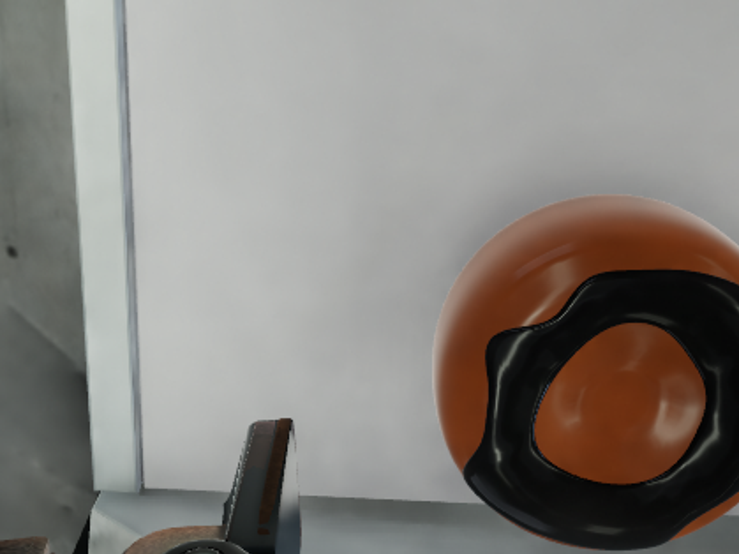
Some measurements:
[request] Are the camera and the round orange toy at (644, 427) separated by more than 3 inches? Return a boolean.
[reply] True
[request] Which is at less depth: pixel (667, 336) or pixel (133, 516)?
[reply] Pixel (667, 336).
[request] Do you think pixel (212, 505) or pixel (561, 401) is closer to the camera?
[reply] Pixel (561, 401).
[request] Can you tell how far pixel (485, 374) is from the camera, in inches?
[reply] 6.7 inches.
